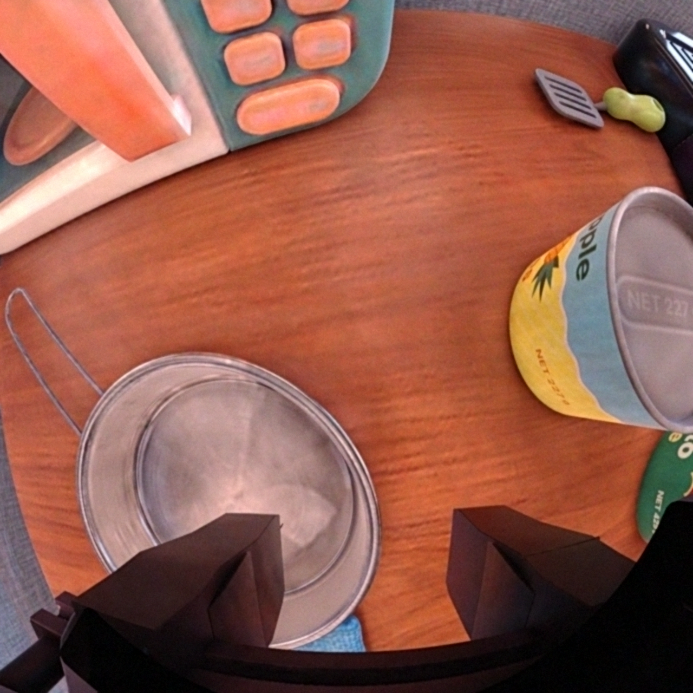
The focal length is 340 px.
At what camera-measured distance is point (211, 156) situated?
4.56 inches

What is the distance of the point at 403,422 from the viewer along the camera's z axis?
11.1 cm

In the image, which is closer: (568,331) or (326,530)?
(568,331)

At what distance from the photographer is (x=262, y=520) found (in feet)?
0.204

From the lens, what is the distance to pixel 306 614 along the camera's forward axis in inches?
3.43

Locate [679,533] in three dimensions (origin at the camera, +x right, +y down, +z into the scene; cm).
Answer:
(1.6, 0.9, 0.9)

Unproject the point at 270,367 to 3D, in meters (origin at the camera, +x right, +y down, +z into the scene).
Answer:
(-0.025, 0.007, 0.113)

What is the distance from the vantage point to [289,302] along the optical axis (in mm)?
115

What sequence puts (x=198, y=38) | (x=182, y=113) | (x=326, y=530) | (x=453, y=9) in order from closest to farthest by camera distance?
(x=198, y=38), (x=182, y=113), (x=326, y=530), (x=453, y=9)

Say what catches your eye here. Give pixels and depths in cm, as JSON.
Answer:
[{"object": "silver metal pot", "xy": [167, 474], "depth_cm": 10.9}]

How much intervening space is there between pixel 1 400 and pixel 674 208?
29.1 centimetres

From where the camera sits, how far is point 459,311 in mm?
114

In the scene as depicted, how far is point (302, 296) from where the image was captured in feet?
0.378

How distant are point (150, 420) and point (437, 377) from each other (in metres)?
0.104

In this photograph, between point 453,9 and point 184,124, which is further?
point 453,9

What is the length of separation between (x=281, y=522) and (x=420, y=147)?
0.492 feet

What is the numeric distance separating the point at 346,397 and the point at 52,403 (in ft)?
0.436

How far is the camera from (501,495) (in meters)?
0.107
